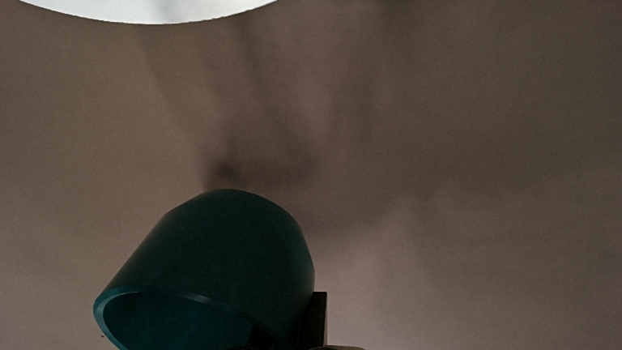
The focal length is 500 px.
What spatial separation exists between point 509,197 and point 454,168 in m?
0.02

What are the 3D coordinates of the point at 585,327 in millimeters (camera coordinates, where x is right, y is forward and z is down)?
(120, 218, 67)

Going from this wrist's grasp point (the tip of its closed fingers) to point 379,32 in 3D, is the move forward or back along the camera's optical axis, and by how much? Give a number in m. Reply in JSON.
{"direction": "back", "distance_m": 0.032}

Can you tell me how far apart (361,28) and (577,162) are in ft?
0.25

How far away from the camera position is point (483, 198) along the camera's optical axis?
0.17 m

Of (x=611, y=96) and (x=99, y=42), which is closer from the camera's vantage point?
(x=611, y=96)

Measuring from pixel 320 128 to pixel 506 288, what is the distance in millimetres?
112

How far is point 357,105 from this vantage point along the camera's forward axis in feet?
0.49

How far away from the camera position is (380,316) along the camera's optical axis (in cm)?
24.9

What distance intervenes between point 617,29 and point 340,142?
0.08 metres

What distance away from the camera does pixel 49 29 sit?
150mm

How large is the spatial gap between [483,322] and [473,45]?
15.3cm

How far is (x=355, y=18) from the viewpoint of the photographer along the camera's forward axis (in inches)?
5.01

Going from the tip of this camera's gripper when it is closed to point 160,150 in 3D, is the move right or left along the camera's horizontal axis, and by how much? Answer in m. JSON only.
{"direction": "left", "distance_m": 0.051}

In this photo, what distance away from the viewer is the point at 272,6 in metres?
0.13

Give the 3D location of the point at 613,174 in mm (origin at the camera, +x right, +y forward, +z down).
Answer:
(91, 150, 0)

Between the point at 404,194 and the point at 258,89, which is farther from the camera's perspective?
the point at 404,194

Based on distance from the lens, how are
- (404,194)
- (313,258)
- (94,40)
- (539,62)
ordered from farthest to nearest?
(313,258)
(404,194)
(94,40)
(539,62)

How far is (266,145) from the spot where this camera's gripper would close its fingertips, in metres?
0.06

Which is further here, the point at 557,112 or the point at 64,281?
the point at 64,281

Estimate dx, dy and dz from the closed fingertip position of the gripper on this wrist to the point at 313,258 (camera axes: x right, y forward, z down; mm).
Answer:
(5, 60, -9)

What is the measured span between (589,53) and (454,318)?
150 mm

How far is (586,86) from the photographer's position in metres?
0.13

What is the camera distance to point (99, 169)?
0.20 meters

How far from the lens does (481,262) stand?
198 mm

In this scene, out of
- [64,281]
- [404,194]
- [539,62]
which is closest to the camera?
[539,62]

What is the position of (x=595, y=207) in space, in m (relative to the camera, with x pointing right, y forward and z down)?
(0.092, 0.162, 0.010)
